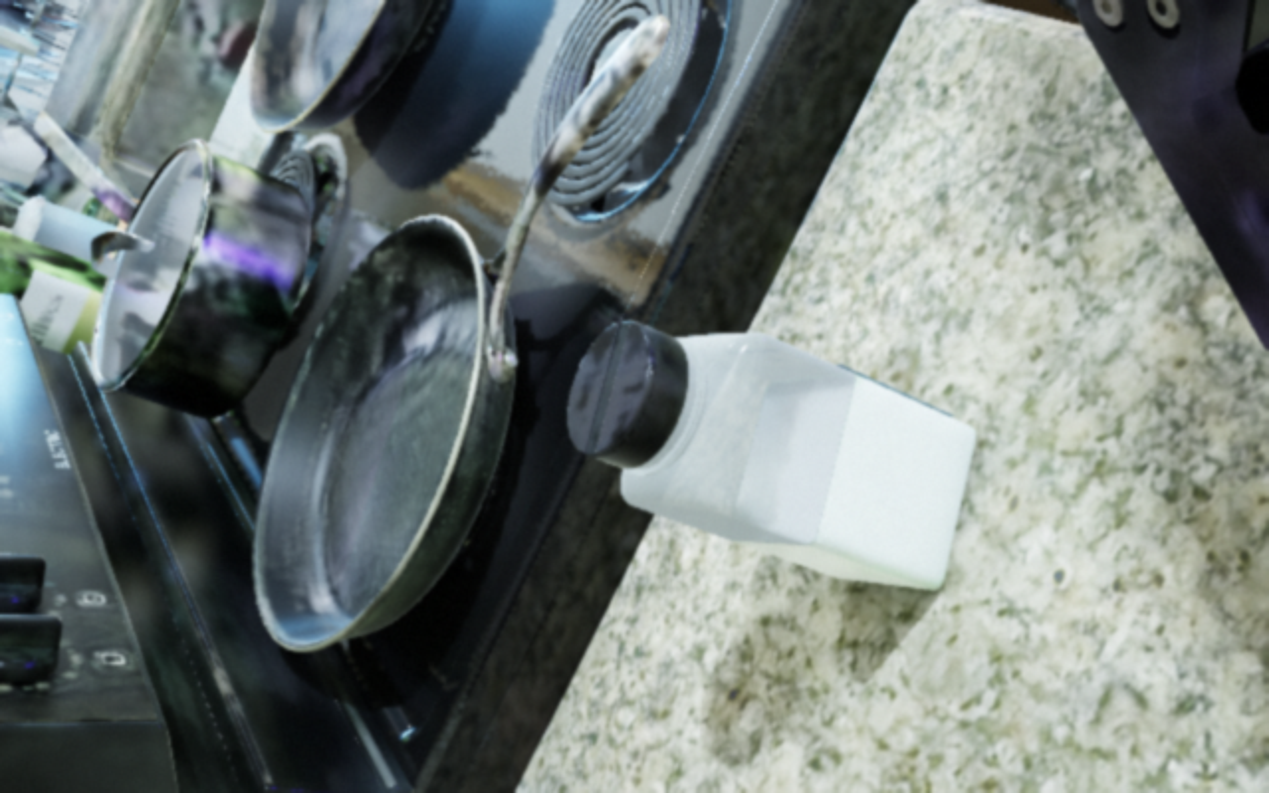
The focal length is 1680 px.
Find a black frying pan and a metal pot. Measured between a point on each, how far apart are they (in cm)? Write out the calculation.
Black frying pan: pixel (417, 486), depth ~ 101.7 cm
Metal pot: pixel (213, 310), depth ~ 126.7 cm
Gap in the image plane ~ 22.1 cm
Depth gap = 126.7 - 101.7 = 25.0 cm
Distance = sqrt(gap in the image plane**2 + depth gap**2) = sqrt(22.1**2 + 25.0**2) = 33.4 cm
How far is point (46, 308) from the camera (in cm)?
167.5
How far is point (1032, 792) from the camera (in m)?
0.651
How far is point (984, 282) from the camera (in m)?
0.767
